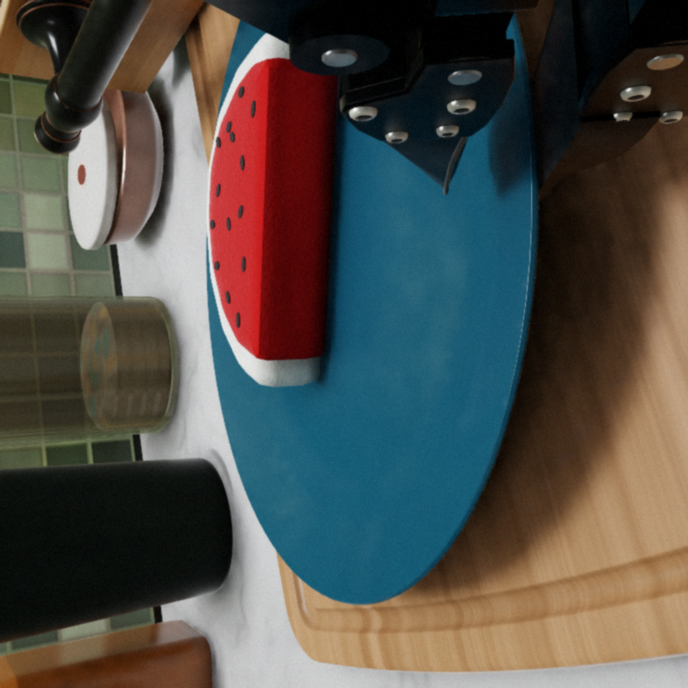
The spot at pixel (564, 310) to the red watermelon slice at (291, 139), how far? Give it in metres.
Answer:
0.122m
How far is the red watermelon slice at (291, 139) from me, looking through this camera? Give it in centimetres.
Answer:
28.6cm
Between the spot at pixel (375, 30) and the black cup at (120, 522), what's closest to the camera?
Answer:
The spot at pixel (375, 30)
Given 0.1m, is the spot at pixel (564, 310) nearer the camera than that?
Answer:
No
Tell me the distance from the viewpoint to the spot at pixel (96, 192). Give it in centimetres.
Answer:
53.4cm
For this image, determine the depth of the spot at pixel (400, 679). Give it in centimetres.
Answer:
31.7cm
